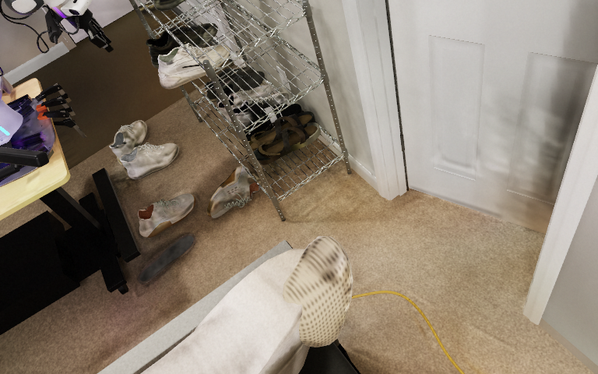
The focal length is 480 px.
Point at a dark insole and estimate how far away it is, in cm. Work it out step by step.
Position in the image: (181, 251)
Edges: (137, 279), (195, 236)
Apparent span = √((195 − 137)² + (279 − 236)²) = 72 px
True span ≈ 31.0 cm
Depth = focal length × true span / apparent span = 480 × 31.0 / 72 = 206.7 cm
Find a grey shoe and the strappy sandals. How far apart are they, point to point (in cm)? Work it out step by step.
Grey shoe: at (158, 222), depth ≈ 223.0 cm
Strappy sandals: at (277, 149), depth ≈ 216.5 cm
Difference across the image ≈ 64.5 cm
Depth difference = 223.0 − 216.5 = 6.5 cm
Straight-line distance = √(difference across the image² + depth difference²) = √(64.5² + 6.5²) = 64.8 cm
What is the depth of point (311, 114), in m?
2.236
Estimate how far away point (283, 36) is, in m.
1.983
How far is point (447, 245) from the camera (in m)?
1.885
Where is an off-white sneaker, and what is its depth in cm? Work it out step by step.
Position in the image: (150, 163)
Edges: (126, 168), (177, 145)
Apparent span = √((177 − 126)² + (168 − 145)²) = 56 px
True span ≈ 28.0 cm
Depth = focal length × true span / apparent span = 480 × 28.0 / 56 = 240.0 cm
